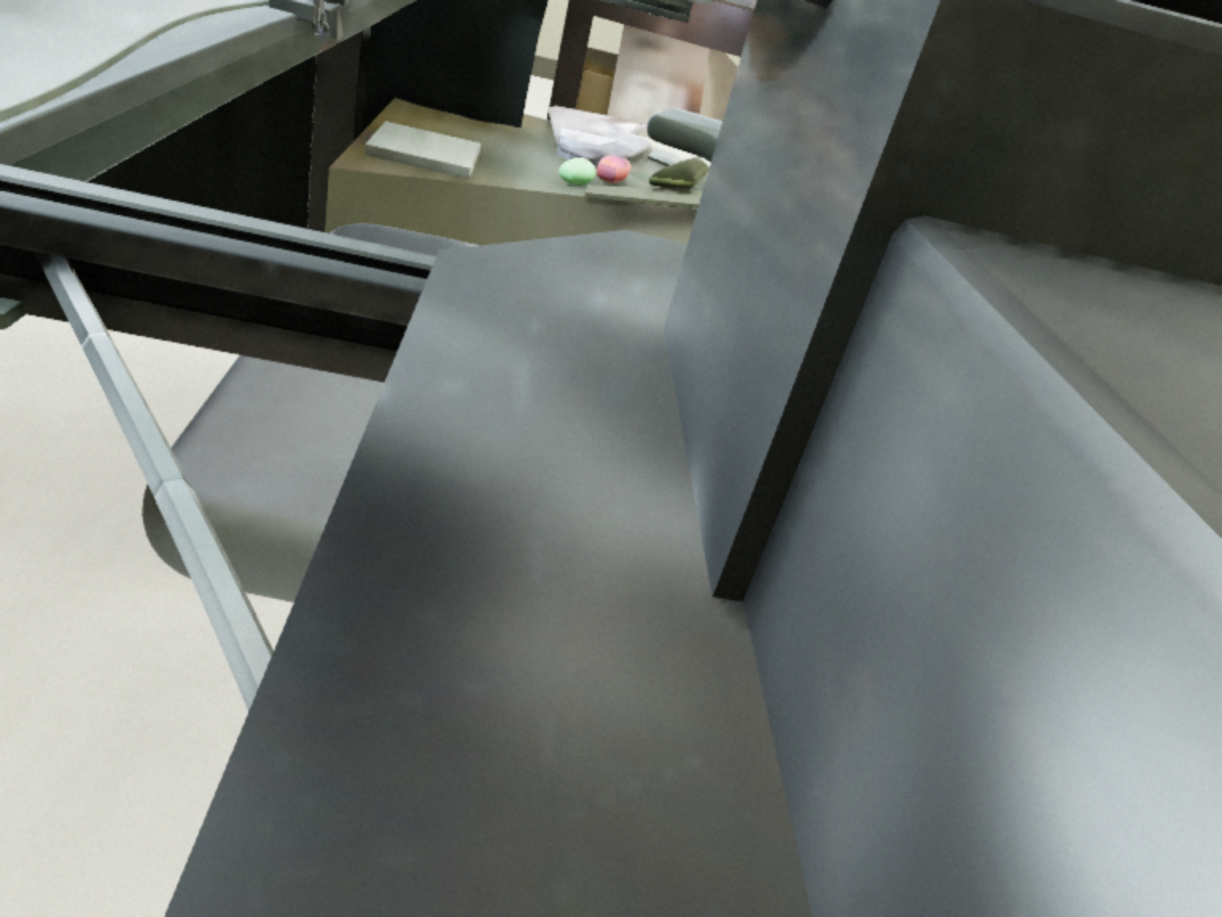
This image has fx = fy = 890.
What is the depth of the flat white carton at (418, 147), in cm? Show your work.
Real size ≈ 11.2 cm
Edge pixels: (371, 137), (475, 160)
Size in the image = √((475 - 371)² + (160 - 137)²) = 107 px
Depth = focal length · real size / size in the image = 890 · 11.2 / 107 = 93.2 cm
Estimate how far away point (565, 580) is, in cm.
8.9
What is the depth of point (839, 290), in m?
0.075
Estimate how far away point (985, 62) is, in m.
0.066
